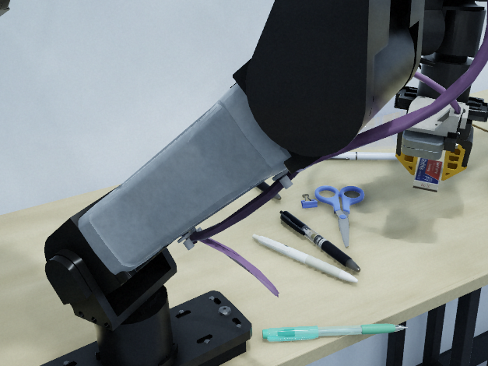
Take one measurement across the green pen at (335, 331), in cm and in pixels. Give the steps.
Physical size ≈ 13.5 cm
Edge pixels: (262, 335), (406, 328)
Size in pixels = sqrt((406 - 262)^2 + (335 - 328)^2) = 144 px
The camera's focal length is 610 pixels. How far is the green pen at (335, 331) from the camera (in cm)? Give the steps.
Distance from the camera = focal length * physical size / size in pixels = 610 * 13.5 / 144 = 57.2 cm
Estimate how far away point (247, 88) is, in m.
0.30
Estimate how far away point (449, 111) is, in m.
0.62
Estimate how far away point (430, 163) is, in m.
0.74
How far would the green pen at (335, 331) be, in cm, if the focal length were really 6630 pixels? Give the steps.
Distance from the camera = focal length * physical size / size in pixels = 6630 * 13.5 / 144 = 621.6 cm
